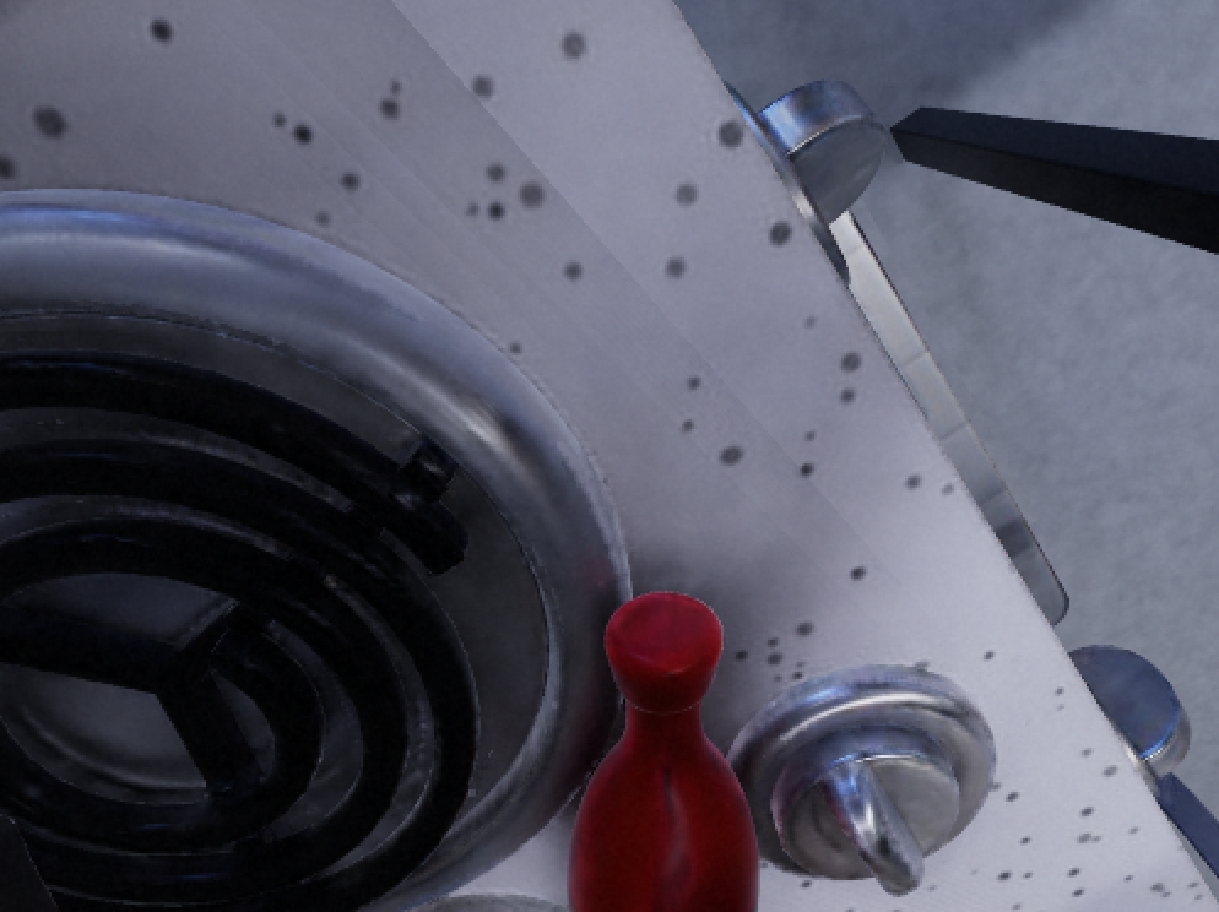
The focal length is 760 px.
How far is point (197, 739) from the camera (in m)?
0.117
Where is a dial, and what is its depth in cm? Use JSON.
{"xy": [822, 795], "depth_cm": 13.4}
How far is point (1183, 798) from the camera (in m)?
0.327
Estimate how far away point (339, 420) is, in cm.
10.3
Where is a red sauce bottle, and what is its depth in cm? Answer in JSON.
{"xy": [705, 847], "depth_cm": 11.5}
